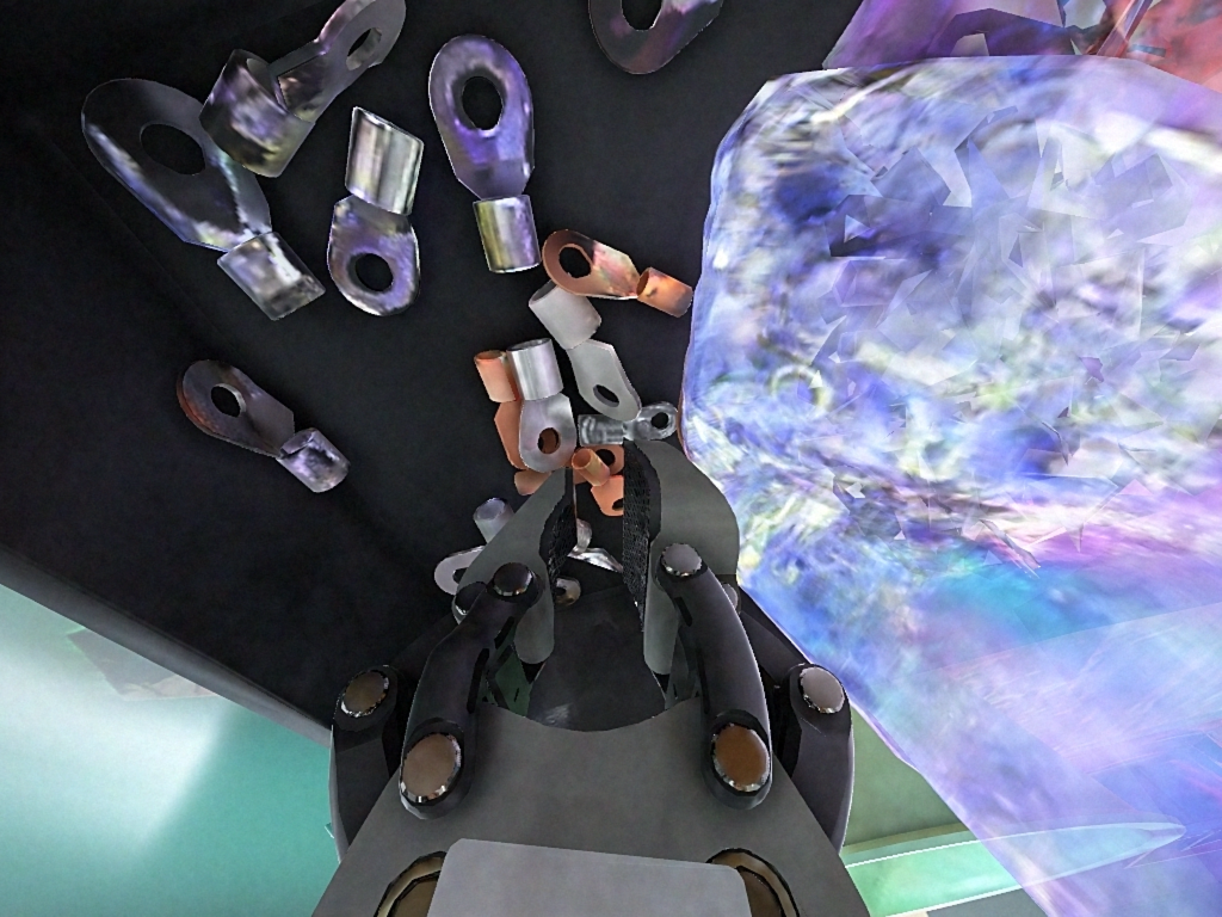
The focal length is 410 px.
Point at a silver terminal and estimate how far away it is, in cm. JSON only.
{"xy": [368, 228], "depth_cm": 9.8}
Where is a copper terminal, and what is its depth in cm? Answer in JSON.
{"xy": [598, 477], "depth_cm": 13.8}
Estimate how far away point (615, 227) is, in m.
0.107
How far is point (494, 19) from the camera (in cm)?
8.3
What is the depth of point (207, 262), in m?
0.101
